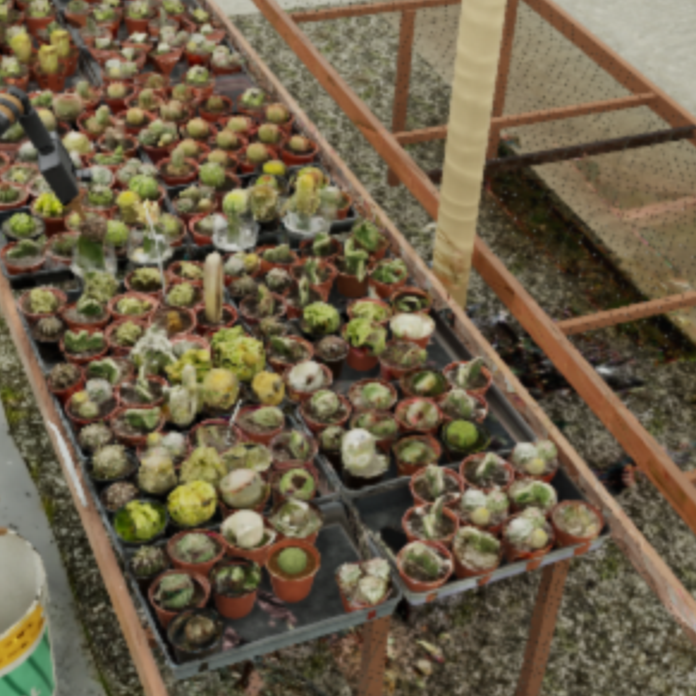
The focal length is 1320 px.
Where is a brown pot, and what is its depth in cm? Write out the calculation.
Position in the image: (94, 393)
Opposite edges: (69, 416), (114, 394)
Size in pixels = √((114 − 69)² + (416 − 394)²) = 50 px
Real size ≈ 9.8 cm
Distance from the camera = focal length × real size ÷ size in pixels = 1320 × 9.8 ÷ 50 = 258.7 cm
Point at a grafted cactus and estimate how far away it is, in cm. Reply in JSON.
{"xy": [92, 245], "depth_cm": 287.0}
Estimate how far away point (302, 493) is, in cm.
238.4
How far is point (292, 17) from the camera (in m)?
4.172
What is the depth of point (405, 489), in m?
2.486
